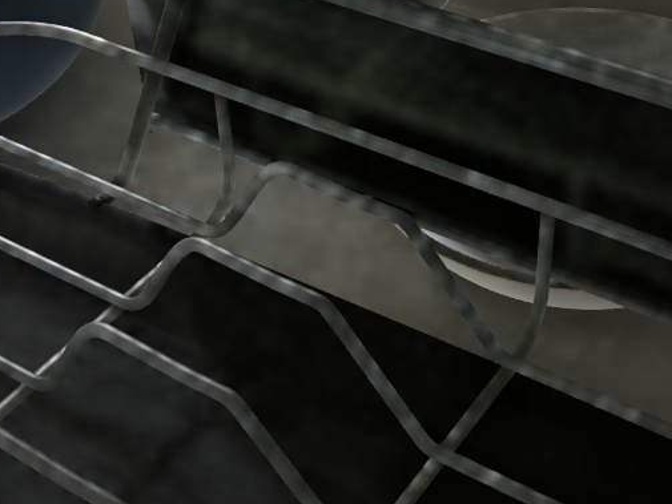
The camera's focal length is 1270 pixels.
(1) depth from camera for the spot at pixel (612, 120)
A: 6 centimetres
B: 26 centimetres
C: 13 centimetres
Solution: B
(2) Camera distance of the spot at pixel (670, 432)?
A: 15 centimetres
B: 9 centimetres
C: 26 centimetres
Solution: C
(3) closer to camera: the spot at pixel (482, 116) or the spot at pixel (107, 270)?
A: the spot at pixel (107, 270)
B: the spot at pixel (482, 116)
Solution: B
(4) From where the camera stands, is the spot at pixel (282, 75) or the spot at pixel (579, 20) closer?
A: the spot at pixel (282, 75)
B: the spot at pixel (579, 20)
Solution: A
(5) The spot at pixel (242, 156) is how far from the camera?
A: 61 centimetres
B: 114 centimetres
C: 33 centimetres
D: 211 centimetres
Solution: C
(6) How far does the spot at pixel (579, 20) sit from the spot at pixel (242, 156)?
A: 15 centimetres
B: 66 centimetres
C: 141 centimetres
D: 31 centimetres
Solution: A
